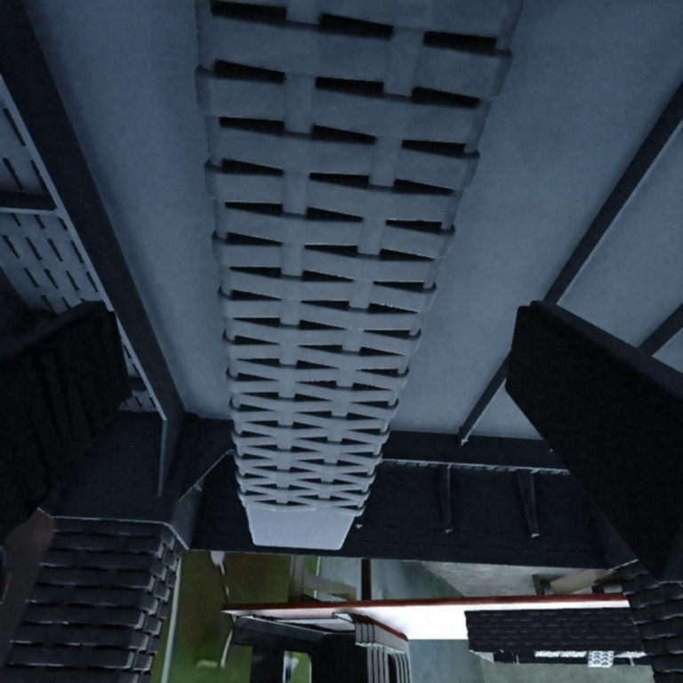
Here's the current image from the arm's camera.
Q1. Please determine whether the surface at (523, 133) is closer to the camera than the surface at (495, 559). Write 1 for yes and 0 for no.
A1. 1

Q2. What depth does the camera see the surface at (453, 14) at (inches)?
A2. ~2.8 in

Q3. For this image, determine the depth of the surface at (331, 382). [inches]
A3. ~5.7 in

Q4. Say which is nearer to the lens: the surface at (315, 485) or the surface at (335, 333).
A4. the surface at (335, 333)

Q5. Find the distance between the surface at (498, 298) and the camera. [inches]
A5. ~8.2 in

Q6. how far the surface at (453, 14) from the surface at (498, 298)
[inches]
A6. ~6.0 in

Q7. How far is it from the surface at (331, 382) over to the surface at (315, 485) (inches)?
A7. ~2.9 in

